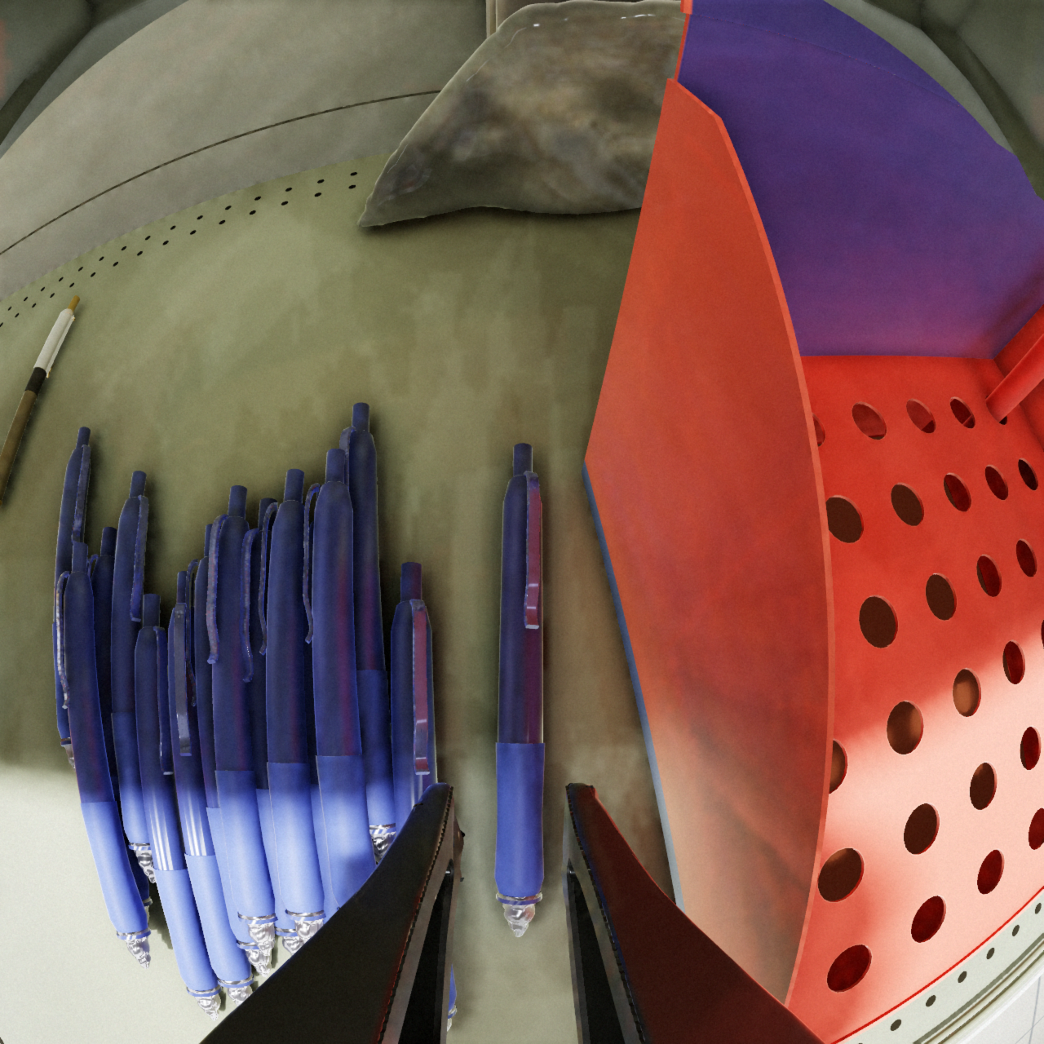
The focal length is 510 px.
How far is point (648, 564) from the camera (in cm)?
10.7
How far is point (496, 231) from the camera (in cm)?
21.1
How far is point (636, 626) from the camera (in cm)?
12.3
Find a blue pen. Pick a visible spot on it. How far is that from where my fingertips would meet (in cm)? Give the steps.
Where the fingertips would meet: at (509, 805), depth ≈ 8.8 cm
Blue pen: at (521, 696), depth ≈ 12.3 cm
Forward = object depth - fingertip depth = 12.3 - 8.8 = 3.5 cm
Right of the fingertips ≈ 0.2 cm
Down from the fingertips ≈ -1.1 cm
Straight-line distance = √(forward² + right² + down²) = √(3.5² + 0.2² + (-1.1)²) = 3.7 cm
